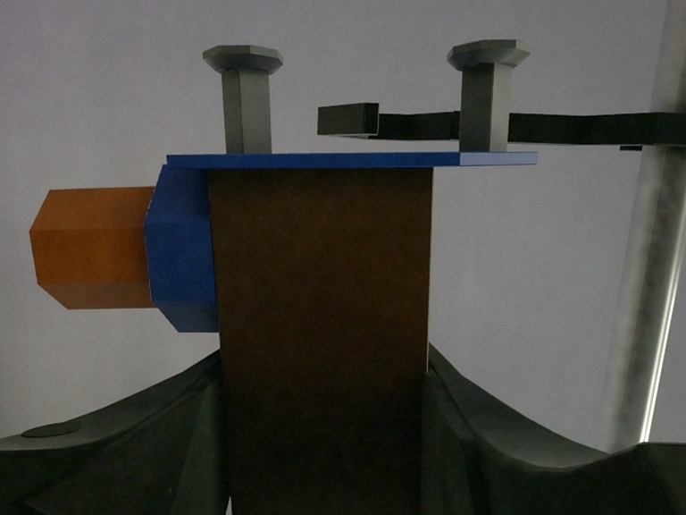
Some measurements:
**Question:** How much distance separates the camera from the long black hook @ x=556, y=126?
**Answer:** It's about 159 millimeters away.

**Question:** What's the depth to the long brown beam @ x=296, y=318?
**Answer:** Around 107 millimeters.

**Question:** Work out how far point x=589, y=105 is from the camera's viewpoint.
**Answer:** Point x=589, y=105 sits about 464 millimeters away.

